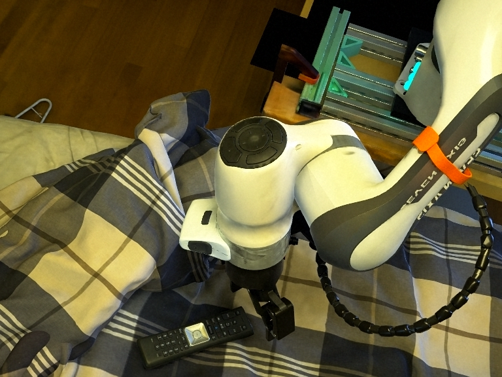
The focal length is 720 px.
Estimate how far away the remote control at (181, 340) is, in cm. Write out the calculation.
True size ≈ 18.5 cm
Opposite edges: (140, 354), (248, 319)
Size in pixels = √((248 - 140)² + (354 - 319)²) = 114 px
Depth = focal length × true size / size in pixels = 720 × 18.5 / 114 = 116.8 cm
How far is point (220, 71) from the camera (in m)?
2.359
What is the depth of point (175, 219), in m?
1.063
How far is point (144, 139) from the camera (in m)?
1.110
